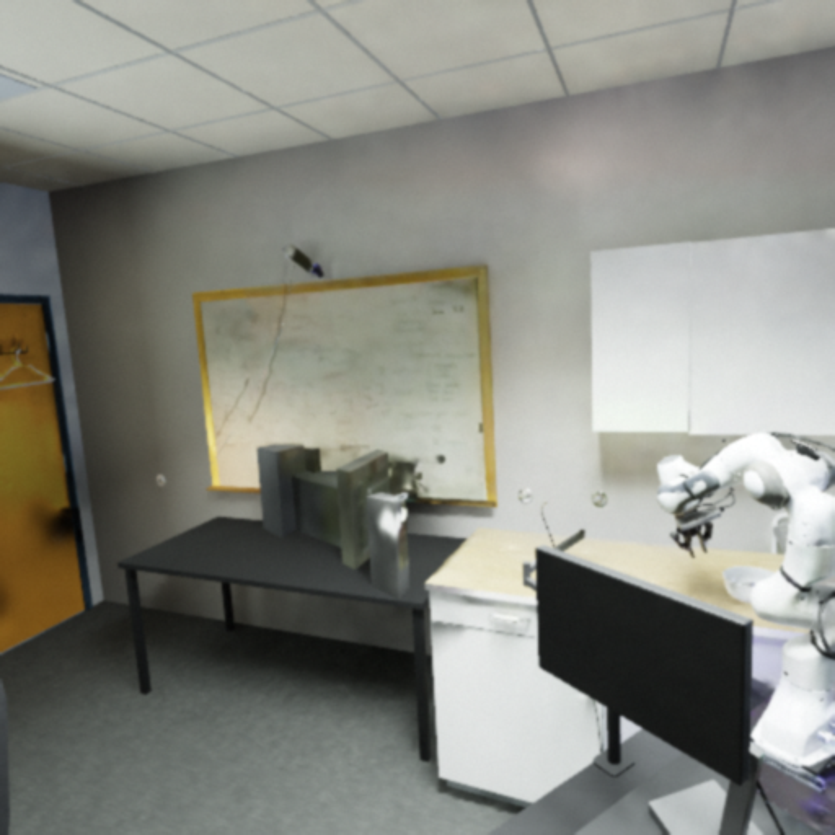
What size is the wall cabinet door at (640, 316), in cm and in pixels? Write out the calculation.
True span ≈ 75.4 cm
Opposite edges: (640, 246), (640, 432)
Span in pixels = 432 − 246 = 186 px
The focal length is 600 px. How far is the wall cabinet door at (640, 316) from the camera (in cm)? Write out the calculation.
Distance from the camera = focal length × true span ÷ span in pixels = 600 × 75.4 ÷ 186 = 243.2 cm
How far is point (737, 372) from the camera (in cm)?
233.4
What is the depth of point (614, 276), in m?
2.44
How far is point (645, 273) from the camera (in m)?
2.40
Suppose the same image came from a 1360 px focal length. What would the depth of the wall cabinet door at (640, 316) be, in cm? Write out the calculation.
Distance from the camera = focal length × true span ÷ span in pixels = 1360 × 75.4 ÷ 186 = 551.3 cm
